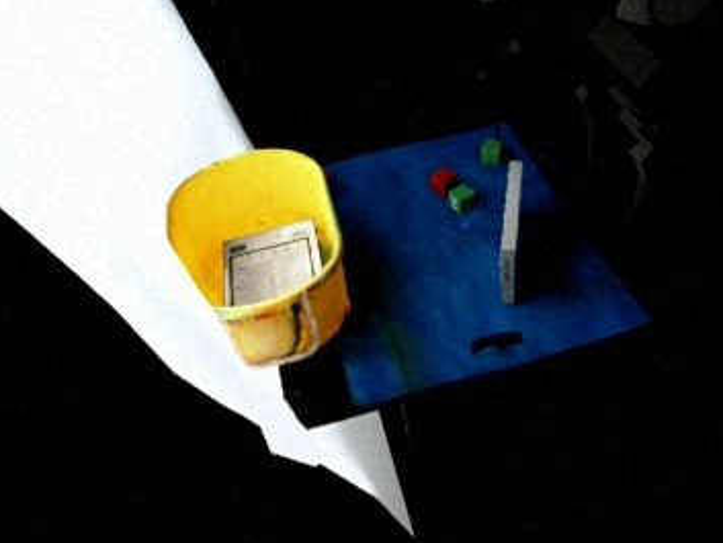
how far away is the box at pixel [513, 218] from the camera in this shot
[centimeters]

82.9 cm

Find out if the spot at [691, 435] is farther than 230 cm from the camera

no

Find the depth of the spot at [234, 197]. [centimeters]

97.4 cm

depth of the spot at [547, 64]
[centimeters]

80.3 cm

Quick sanity check: the spot at [332, 394] more than 200 cm out from the camera?

no

